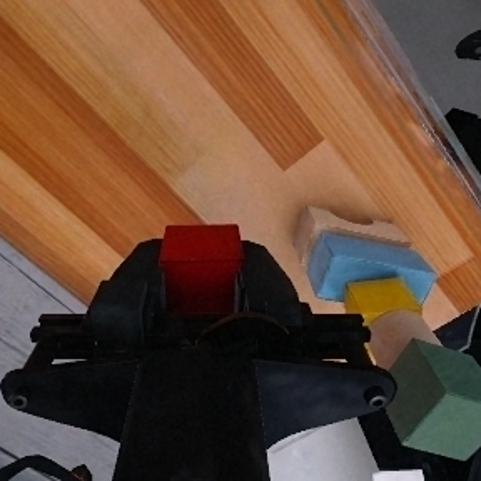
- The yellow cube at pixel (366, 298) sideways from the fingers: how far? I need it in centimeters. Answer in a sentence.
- I need to move sideways to line up with the yellow cube at pixel (366, 298), and the move is 8.2 cm to the right.
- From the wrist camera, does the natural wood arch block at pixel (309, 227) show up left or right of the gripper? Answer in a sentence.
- The lateral correction needed for the natural wood arch block at pixel (309, 227) is to the right.
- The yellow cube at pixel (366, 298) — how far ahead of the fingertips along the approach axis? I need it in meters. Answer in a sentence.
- The along-axis distance from the fingertips to the yellow cube at pixel (366, 298) works out to 0.034 m.
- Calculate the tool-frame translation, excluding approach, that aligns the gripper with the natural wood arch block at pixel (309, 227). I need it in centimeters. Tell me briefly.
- It's 6.2 cm to the right and 2.1 cm down.
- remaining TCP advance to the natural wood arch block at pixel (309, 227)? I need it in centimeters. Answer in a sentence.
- Depth-wise, along the approach, the natural wood arch block at pixel (309, 227) lies in front of the fingers by 8.5 cm.
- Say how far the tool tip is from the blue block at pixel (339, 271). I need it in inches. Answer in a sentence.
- From the fingertips, the distance to the blue block at pixel (339, 271) comes to 3.7 in.
